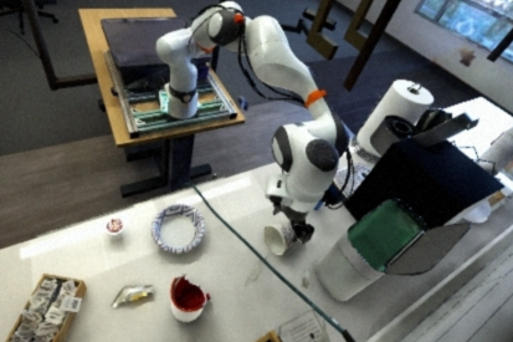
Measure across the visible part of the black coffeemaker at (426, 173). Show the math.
Actual size ≈ 31.3 cm
Edge pixels: (421, 218), (435, 107)
Apparent size = sqrt((435 - 421)^2 + (218 - 107)^2) = 112 px
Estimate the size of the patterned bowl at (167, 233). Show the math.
Actual size ≈ 14.8 cm
Edge pixels: (154, 240), (202, 216)
Apparent size = sqrt((202 - 154)^2 + (240 - 216)^2) = 54 px
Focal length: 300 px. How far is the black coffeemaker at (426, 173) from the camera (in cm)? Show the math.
Depth = focal length * actual size / apparent size = 300 * 31.3 / 112 = 83.8 cm
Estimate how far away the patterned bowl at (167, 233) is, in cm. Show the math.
Depth = focal length * actual size / apparent size = 300 * 14.8 / 54 = 82.2 cm
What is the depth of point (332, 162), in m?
0.59
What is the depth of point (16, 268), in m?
0.72
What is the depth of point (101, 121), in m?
2.28
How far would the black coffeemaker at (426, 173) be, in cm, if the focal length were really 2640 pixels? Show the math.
Depth = focal length * actual size / apparent size = 2640 * 31.3 / 112 = 737.8 cm
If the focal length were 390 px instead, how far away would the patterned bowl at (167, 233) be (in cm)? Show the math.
Depth = focal length * actual size / apparent size = 390 * 14.8 / 54 = 106.9 cm
